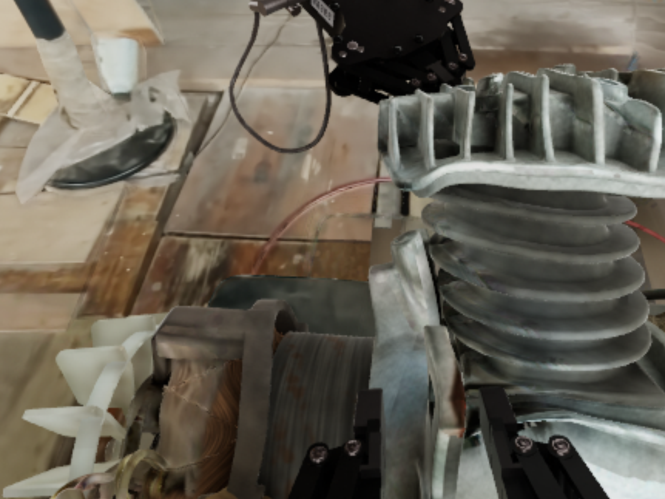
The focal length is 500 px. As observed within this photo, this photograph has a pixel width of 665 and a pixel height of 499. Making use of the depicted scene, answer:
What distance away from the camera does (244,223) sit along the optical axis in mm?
1362

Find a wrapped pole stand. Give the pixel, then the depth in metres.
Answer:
(139, 136), 1.526 metres

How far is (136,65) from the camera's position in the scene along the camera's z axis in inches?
64.30

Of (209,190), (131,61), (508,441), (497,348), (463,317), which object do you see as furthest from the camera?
(131,61)

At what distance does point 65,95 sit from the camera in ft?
4.61

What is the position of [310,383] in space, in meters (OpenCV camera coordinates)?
(-0.008, 0.057, 0.223)

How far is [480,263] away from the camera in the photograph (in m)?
0.20

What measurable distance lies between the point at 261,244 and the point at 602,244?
1.18 meters

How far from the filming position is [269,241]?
1303mm

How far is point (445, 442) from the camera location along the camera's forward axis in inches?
5.94

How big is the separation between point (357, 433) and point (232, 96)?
0.820 feet

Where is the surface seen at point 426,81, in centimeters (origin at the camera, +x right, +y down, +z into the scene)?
(4.9, -8.8, 24.9)

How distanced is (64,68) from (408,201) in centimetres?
98.4

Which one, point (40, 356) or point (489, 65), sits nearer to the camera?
point (40, 356)

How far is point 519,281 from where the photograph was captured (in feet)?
0.60

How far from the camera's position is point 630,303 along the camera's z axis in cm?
19.7

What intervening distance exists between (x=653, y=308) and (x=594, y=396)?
254 millimetres

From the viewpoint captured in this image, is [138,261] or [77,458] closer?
[77,458]
